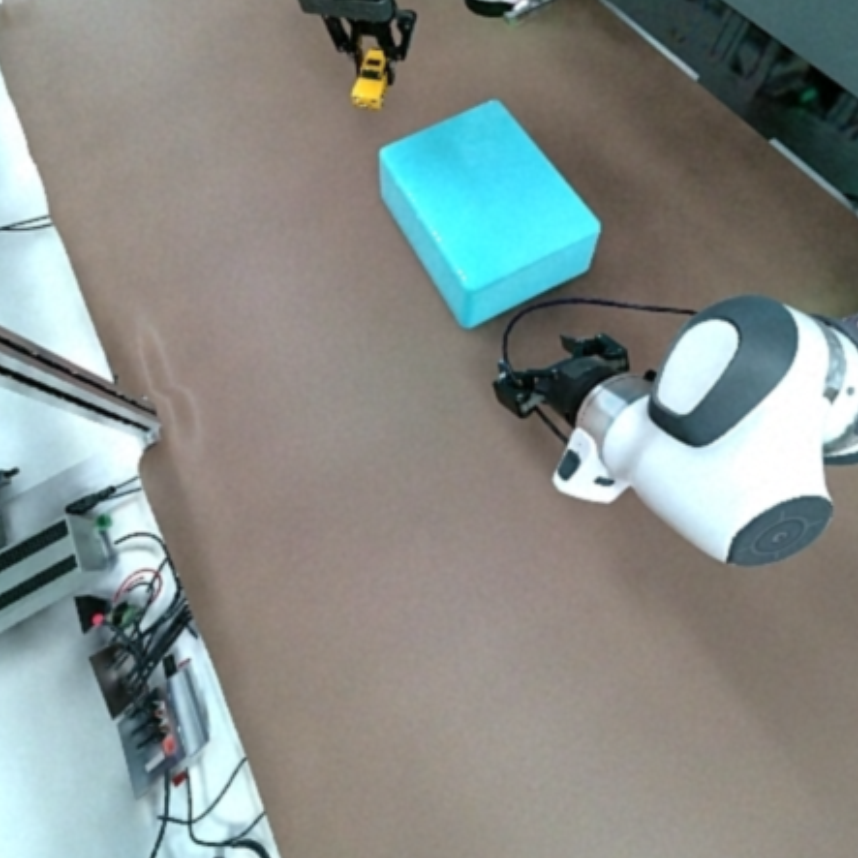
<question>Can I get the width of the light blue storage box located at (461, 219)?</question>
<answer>~9.8 in</answer>
